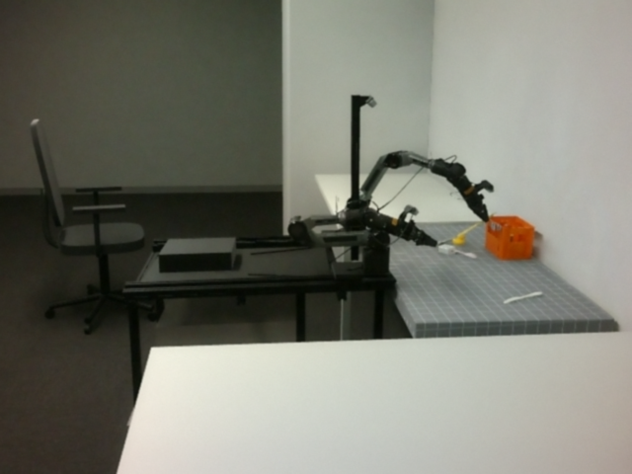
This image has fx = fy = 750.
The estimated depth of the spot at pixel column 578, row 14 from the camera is 8.4 ft.
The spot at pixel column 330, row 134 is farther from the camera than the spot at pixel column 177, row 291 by 6.8 ft.
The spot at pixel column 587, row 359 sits 6.4 ft from the camera.
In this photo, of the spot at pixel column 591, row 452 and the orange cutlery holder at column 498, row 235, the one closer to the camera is the spot at pixel column 591, row 452.
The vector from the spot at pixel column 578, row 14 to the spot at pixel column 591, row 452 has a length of 5.3 ft.
